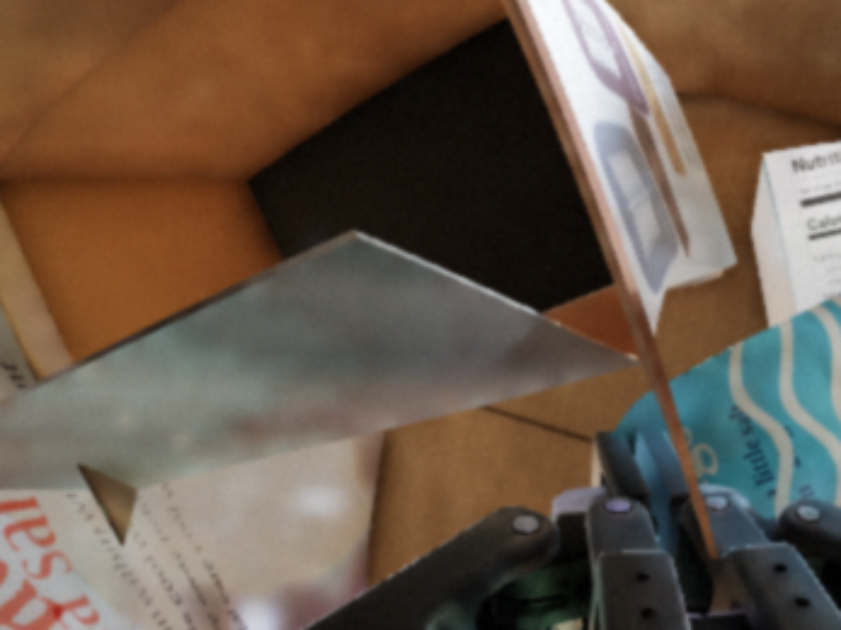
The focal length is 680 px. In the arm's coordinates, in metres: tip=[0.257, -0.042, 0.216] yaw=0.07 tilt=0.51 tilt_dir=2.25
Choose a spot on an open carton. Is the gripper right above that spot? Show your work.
Open carton: at (279, 146)
Spot straight below the gripper: (663, 450)
Error right in the image ≈ -0.110 m
Error up in the image ≈ 0.103 m
Image right, in the arm's axes = (cos(yaw), sin(yaw)) = (cos(0.07), sin(0.07)) = (0.998, 0.070)
Image up, in the arm's axes = (-sin(yaw), cos(yaw)) = (-0.070, 0.998)
Move = error right * image right + error up * image up = -0.110 * (0.998, 0.070) + 0.103 * (-0.070, 0.998) = (-0.117, 0.095) m
New position = tip + move = (0.257, -0.042) + (-0.117, 0.095) = (0.140, 0.053) m
Distance to move = sqrt((-0.117)^2 + 0.095^2) = 0.151 m
Lined up (within 0.02 m)? 0.151 >= 0.02, so no
